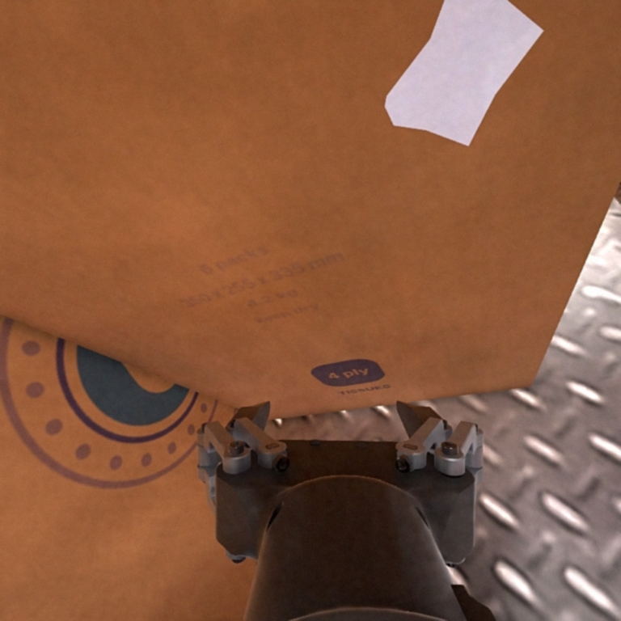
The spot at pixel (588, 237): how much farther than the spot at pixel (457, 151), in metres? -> 0.029 meters
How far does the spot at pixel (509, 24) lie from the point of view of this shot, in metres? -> 0.065 meters
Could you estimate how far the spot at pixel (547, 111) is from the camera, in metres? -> 0.079 meters
